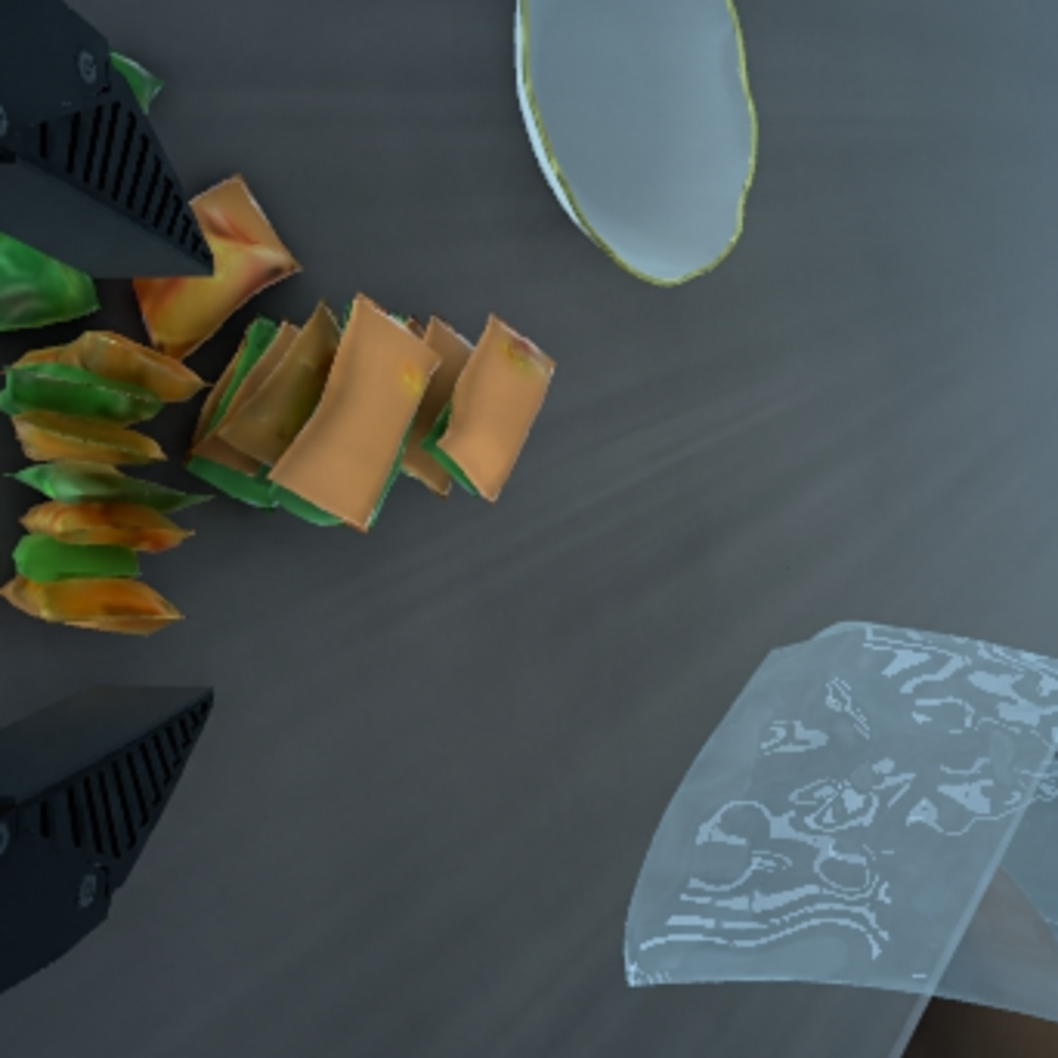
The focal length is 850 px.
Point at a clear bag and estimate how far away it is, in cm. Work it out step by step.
Pixel: (1037, 805)
Edges: (995, 1008), (1035, 653)
Span in the image = sqrt((1035 - 995)^2 + (1008 - 653)^2) = 357 px
Physical span: about 14.1 cm
Depth = focal length * physical span / span in the image = 850 * 14.1 / 357 = 33.6 cm
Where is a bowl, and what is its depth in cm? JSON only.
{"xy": [657, 7], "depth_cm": 37.4}
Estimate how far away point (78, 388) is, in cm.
17.8
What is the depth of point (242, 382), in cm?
22.6
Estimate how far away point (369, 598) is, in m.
0.28
